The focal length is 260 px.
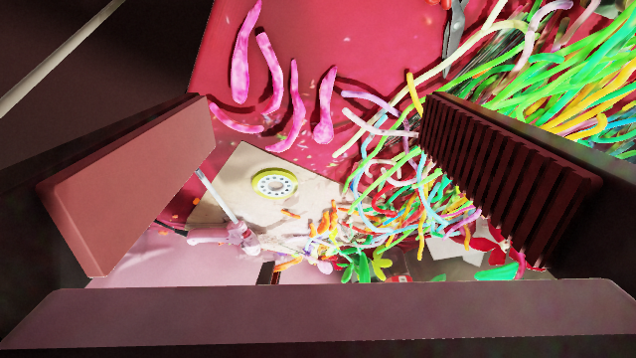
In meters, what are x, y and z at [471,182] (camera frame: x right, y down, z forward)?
(0.044, 0.001, 0.074)

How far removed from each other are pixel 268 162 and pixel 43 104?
1289mm

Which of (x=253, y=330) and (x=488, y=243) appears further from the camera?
(x=488, y=243)

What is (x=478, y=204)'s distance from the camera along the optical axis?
2.81 inches

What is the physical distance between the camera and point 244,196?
40.5 cm

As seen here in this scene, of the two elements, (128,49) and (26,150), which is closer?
(128,49)

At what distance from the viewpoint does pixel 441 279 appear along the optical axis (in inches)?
19.39

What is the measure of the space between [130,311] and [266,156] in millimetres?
327

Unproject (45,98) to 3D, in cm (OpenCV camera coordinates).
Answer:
(-108.0, -31.7, 103.6)

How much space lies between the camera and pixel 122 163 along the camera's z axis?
0.056 meters

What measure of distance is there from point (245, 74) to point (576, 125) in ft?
1.112

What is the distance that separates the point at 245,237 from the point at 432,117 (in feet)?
1.371

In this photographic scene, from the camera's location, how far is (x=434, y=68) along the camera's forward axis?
0.258 meters

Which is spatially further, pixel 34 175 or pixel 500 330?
pixel 34 175

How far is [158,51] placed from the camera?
0.930 m

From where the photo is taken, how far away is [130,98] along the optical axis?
1.065m

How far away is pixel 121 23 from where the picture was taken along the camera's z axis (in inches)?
33.59
